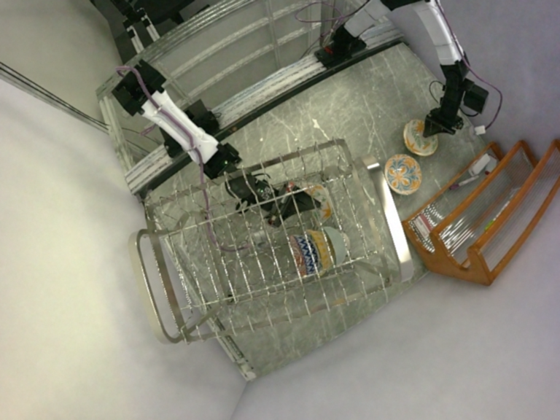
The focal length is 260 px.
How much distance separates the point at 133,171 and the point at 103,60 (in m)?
1.305

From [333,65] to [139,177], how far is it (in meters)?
0.781

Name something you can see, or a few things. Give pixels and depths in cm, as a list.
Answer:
- silver metal dish rack [398, 235]: 32.7 cm
- brown wooden rack [530, 196]: 42.6 cm

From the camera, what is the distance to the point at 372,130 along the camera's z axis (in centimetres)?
76.5

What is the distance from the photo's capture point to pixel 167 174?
822 millimetres

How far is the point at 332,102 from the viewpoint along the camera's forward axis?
30.93 inches

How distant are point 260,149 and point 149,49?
0.723 m

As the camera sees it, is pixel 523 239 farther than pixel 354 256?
No

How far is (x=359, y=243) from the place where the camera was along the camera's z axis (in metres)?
0.734

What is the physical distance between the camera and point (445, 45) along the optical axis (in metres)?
0.444

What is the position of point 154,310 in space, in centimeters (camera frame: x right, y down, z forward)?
(-19.2, 15.4, 34.6)

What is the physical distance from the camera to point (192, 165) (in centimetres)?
80.5

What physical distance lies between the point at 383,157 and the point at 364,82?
0.275 meters

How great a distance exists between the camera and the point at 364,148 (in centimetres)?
76.1

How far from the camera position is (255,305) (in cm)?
74.2

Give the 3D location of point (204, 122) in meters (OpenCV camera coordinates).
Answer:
(-0.242, -0.279, 0.781)

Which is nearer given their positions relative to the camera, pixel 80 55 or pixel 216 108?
pixel 216 108

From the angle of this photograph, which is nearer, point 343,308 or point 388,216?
point 388,216
